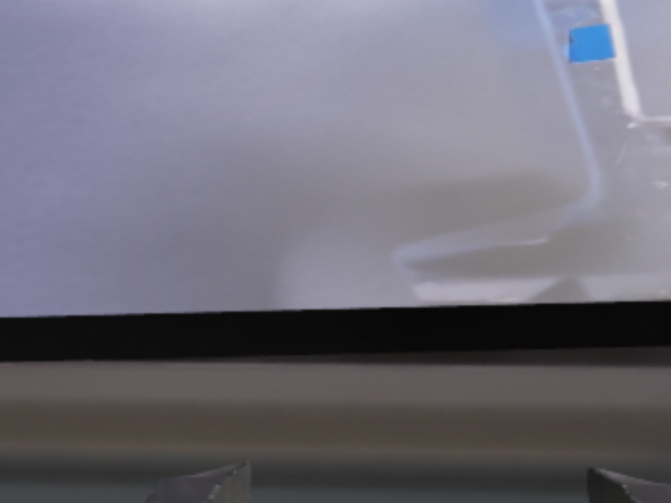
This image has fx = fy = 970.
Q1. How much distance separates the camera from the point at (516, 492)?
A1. 13.7 inches.

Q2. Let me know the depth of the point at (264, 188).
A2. 10.8 inches.

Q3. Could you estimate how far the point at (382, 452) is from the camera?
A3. 12.8 inches.

